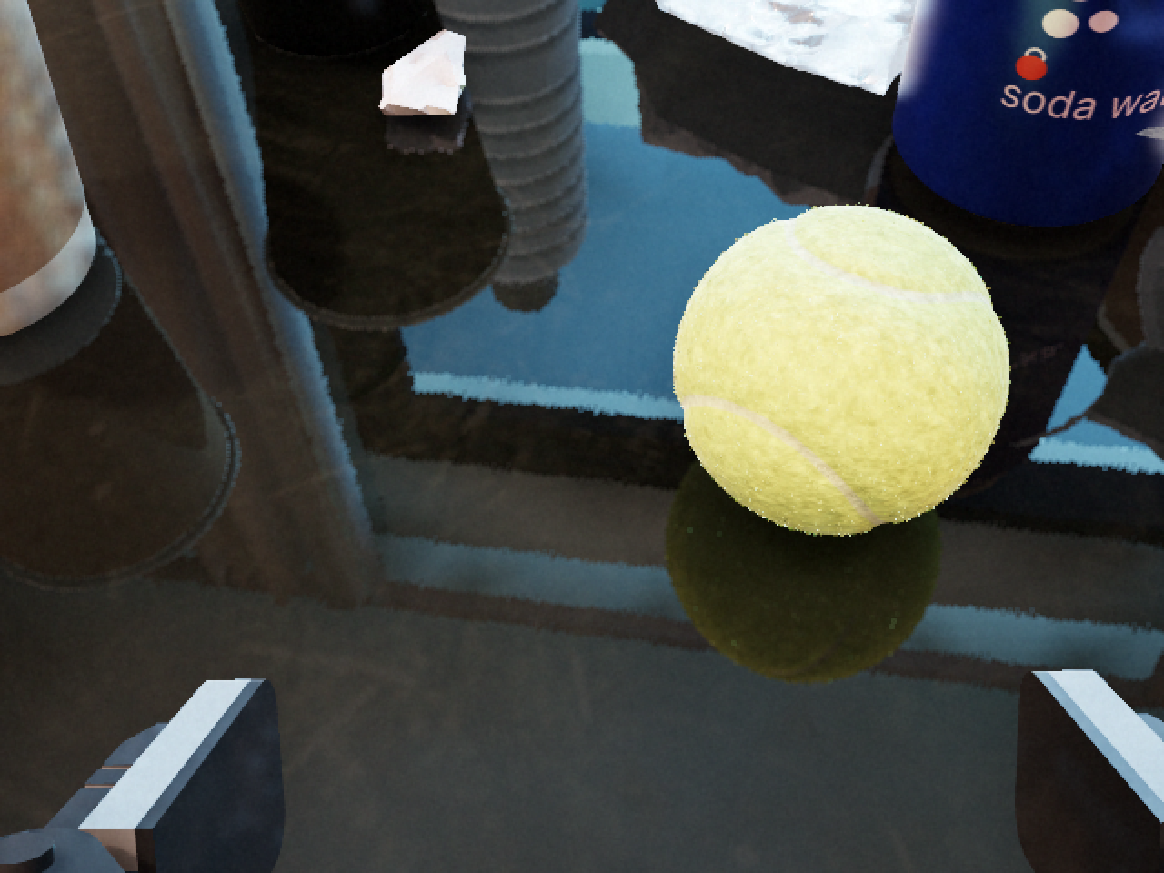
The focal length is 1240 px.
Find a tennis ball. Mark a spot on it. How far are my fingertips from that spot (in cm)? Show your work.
Where the fingertips would meet: at (644, 731), depth ≈ 14.9 cm
Tennis ball: at (821, 421), depth ≈ 20.9 cm
Forward = object depth - fingertip depth = 20.9 - 14.9 = 6.0 cm
Right of the fingertips ≈ 3.3 cm
Down from the fingertips ≈ -3.8 cm
Total distance = √(forward² + right² + down²) = √(6.0² + 3.3² + (-3.8)²) = 7.8 cm
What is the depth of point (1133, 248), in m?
0.299
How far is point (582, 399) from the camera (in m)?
0.276
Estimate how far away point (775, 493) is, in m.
0.222
